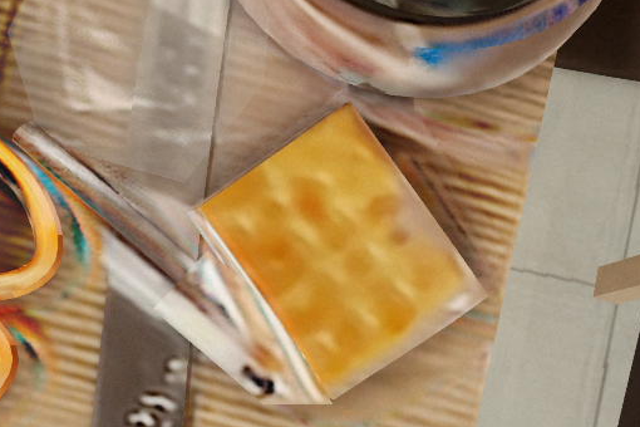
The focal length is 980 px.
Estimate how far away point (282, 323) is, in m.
0.287
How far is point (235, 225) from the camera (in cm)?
28.8
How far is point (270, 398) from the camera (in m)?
0.286
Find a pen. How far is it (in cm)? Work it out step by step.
Pixel: (149, 235)
Edge pixels: (18, 127), (187, 272)
Apparent size = √((187 - 18)² + (272 - 127)²) = 223 px
True size ≈ 6.5 cm
Depth = focal length · true size / apparent size = 980 · 6.5 / 223 = 28.6 cm
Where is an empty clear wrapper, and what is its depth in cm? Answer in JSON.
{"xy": [160, 11], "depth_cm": 29.6}
